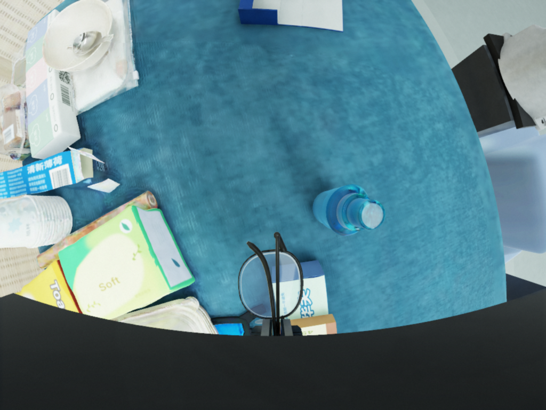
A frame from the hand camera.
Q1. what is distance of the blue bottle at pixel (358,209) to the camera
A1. Estimated at 6.1 inches.

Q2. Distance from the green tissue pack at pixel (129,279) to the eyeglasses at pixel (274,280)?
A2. That's roughly 6.4 inches.

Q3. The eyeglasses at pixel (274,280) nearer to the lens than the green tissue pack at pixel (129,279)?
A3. Yes

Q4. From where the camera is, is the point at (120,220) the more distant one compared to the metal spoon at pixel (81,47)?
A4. No

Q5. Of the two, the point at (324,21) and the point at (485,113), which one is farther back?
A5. The more distant is the point at (485,113).

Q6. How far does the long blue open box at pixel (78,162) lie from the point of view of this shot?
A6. The depth is 10.5 inches.

